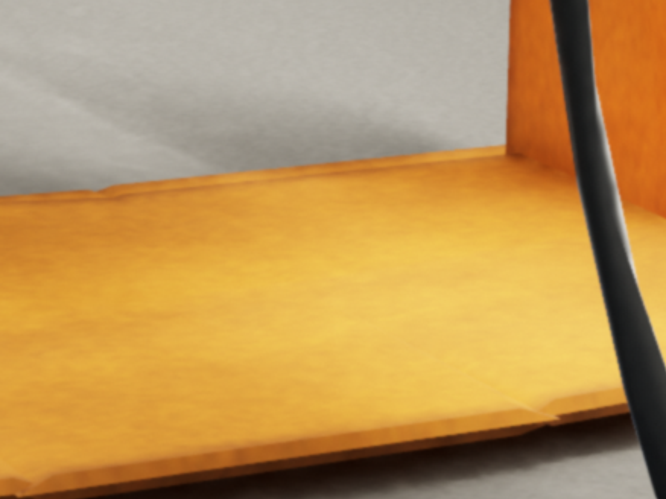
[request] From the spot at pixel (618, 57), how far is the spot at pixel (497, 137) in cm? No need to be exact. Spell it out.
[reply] Eight centimetres.
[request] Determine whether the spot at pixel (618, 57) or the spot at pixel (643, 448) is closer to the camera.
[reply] The spot at pixel (643, 448).
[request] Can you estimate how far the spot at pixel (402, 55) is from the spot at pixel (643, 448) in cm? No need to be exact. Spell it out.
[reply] Fifty-four centimetres.
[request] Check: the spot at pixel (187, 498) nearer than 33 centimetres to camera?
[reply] No.
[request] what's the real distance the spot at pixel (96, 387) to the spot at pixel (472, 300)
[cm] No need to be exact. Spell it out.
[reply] Eight centimetres.
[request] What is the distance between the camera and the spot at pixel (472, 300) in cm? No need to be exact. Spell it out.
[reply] Eighty-seven centimetres.
